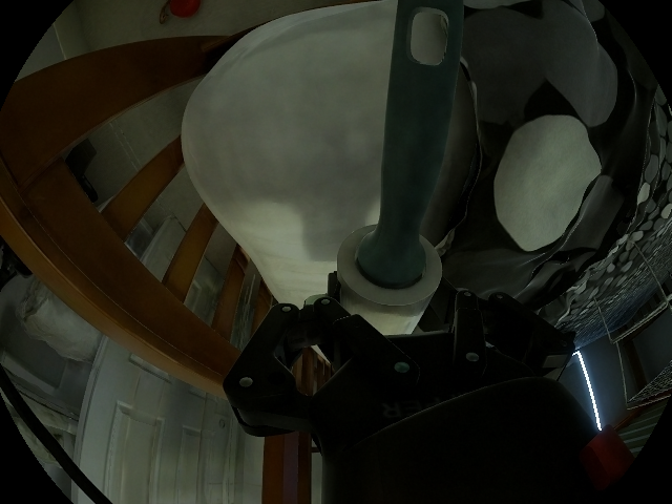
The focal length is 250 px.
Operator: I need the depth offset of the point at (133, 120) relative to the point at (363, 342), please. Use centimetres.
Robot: The point at (133, 120) is farther by 68.4 cm.
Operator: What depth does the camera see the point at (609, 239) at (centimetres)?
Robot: 15.9 cm, roughly.
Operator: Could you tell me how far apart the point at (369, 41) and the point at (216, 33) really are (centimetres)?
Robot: About 86.7 cm apart.
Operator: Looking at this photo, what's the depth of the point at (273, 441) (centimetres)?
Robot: Its depth is about 35.2 cm.
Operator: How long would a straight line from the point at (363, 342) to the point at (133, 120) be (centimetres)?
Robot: approx 131.6 cm
